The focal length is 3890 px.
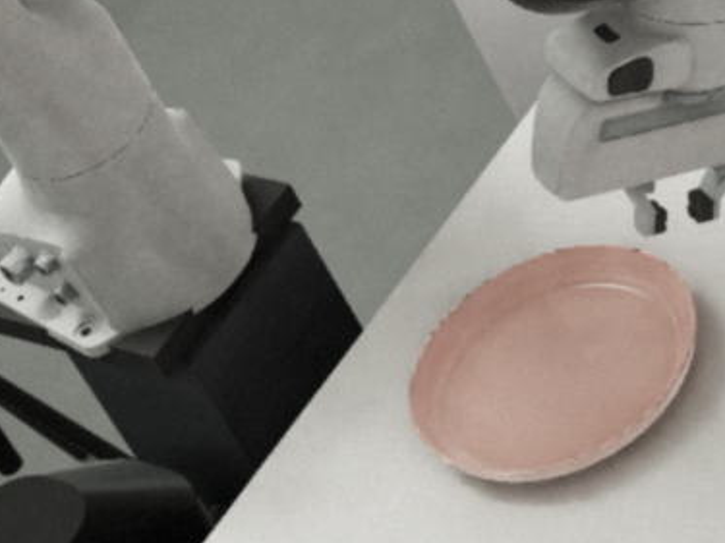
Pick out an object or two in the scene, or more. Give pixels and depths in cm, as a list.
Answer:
- pink plate [522, 371]: 255.9 cm

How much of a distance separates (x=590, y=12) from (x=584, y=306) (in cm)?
22.9

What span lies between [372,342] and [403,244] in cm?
126.2

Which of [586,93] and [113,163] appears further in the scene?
[113,163]

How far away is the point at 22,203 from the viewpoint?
2.72m

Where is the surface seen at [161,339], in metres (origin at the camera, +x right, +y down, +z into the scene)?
(-0.140, 0.047, 2.707)

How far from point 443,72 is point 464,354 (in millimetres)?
1506

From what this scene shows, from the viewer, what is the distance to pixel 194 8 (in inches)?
170.68

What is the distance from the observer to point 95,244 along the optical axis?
2684mm

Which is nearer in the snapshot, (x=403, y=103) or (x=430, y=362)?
(x=430, y=362)

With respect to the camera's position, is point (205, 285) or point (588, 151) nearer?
point (588, 151)

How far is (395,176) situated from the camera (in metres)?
3.99

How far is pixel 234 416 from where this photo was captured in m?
2.76

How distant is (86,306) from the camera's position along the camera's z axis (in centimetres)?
274.7

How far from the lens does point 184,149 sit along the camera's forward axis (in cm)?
270.4

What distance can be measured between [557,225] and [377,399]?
17.7 cm

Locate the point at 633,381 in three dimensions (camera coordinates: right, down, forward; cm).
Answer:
(17.4, 7.1, 251.1)

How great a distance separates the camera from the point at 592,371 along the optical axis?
2532mm
